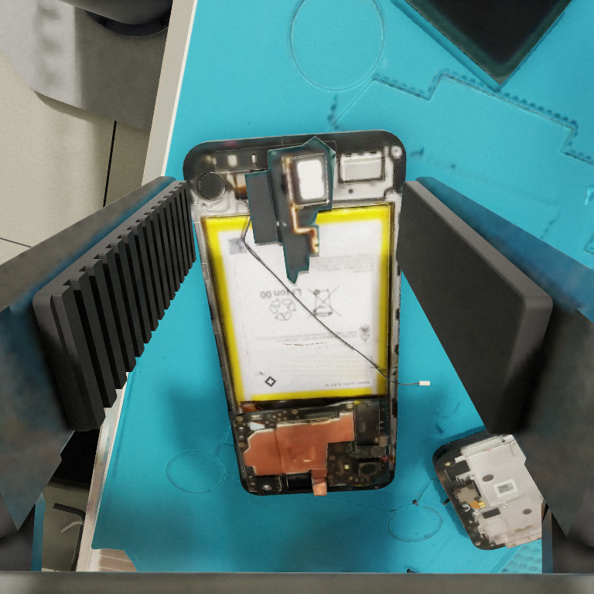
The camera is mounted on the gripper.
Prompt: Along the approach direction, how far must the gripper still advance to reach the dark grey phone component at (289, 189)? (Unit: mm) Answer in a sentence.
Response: In the gripper's forward direction, the gap from the tips to the dark grey phone component at (289, 189) measures 32mm.

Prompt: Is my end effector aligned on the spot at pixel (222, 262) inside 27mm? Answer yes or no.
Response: no

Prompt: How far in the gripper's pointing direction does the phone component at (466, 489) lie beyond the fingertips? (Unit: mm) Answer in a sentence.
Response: Ignoring sideways offset, the phone component at (466, 489) is ahead of the fingertips along the gripper's pointing direction by 23mm.

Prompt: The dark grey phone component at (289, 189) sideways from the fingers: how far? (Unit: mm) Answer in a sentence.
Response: Taken left-right from the claw, the dark grey phone component at (289, 189) is located 2mm to the left.

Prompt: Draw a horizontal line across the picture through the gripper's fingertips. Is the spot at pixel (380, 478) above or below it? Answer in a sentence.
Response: In the picture, the spot at pixel (380, 478) is below the gripper's fingertips.

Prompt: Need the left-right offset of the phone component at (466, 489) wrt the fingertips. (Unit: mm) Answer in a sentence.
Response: Taken left-right from the claw, the phone component at (466, 489) is located 75mm to the right.

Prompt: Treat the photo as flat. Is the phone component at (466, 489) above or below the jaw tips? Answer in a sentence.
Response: The phone component at (466, 489) appears below the jaw tips in the photo.

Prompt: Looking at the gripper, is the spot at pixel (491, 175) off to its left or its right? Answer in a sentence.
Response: To bring the tool in line with the spot at pixel (491, 175), nudge it right.

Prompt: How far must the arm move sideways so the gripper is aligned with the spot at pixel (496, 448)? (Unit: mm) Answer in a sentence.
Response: Centering the tool tip on the spot at pixel (496, 448) calls for a sideways translation of 85mm to the right.

